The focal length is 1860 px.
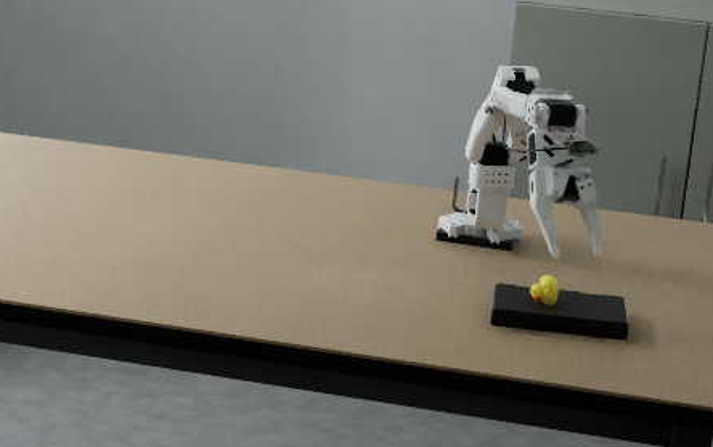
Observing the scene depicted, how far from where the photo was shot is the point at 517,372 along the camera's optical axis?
1.95 m

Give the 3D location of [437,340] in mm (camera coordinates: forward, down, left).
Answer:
(2035, 127, -88)

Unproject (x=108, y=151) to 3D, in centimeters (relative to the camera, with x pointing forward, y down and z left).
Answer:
(278.9, -10.8, 37.3)

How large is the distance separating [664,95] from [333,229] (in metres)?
1.65

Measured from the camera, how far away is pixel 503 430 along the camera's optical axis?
12.812 feet

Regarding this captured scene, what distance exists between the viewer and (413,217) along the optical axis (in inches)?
100.49

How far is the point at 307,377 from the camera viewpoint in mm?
2027

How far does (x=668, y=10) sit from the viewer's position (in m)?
4.03

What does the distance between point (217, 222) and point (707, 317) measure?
64.5 centimetres

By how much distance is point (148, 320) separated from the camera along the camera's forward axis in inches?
79.18

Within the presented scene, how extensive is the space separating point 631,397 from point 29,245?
0.78 metres

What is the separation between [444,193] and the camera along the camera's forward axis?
2705 millimetres

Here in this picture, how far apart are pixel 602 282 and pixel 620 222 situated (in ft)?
1.05

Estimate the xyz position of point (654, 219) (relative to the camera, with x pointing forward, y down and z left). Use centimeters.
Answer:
(265.9, -0.5, -41.8)

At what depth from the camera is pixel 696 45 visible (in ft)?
12.80

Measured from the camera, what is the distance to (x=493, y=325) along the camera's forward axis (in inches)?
82.73
